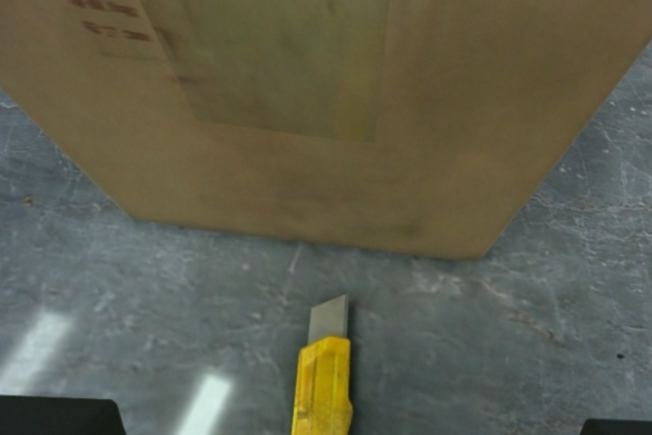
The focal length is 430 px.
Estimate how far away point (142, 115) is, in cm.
14.3
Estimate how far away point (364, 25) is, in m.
0.104
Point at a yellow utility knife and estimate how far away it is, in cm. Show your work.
Pixel: (309, 429)
Edges: (296, 374), (348, 379)
Apparent size = √((348 − 296)² + (379 − 374)²) = 52 px
Real size ≈ 2.2 cm
Depth = focal length × real size ÷ apparent size = 430 × 2.2 ÷ 52 = 18.2 cm
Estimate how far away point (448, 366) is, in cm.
20.2
